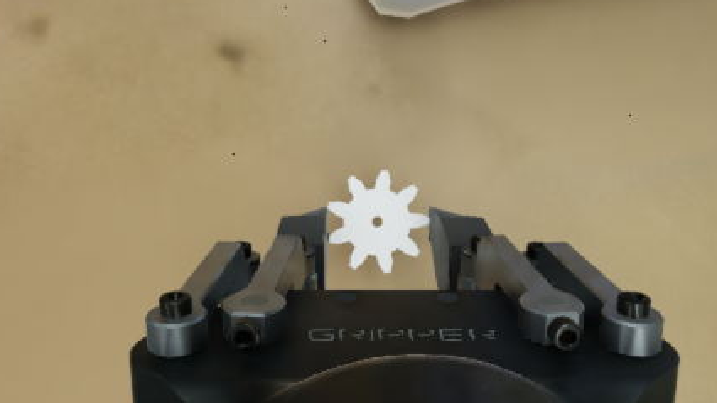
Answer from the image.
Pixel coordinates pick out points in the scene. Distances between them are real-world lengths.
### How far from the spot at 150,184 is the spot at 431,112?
0.109 m.

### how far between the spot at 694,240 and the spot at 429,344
0.189 m.

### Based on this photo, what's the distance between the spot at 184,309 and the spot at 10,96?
0.192 m.

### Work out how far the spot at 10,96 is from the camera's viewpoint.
0.272 m.

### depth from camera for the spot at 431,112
0.275 m.

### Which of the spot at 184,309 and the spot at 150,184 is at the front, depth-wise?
The spot at 184,309.

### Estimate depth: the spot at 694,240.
0.276 m.

